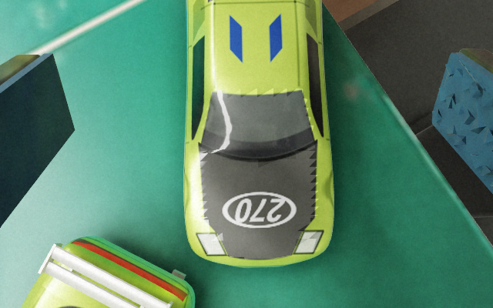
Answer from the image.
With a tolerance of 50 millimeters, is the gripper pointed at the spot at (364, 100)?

No

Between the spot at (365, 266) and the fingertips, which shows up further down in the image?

The spot at (365, 266)

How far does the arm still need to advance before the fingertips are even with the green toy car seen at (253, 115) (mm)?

30 millimeters

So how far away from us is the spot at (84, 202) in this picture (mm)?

160 millimeters

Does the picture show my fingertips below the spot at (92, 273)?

No

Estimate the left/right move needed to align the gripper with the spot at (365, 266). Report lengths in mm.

47 millimeters right

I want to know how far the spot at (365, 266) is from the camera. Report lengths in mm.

154 millimeters

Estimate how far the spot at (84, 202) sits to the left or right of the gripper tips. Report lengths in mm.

68 millimeters left

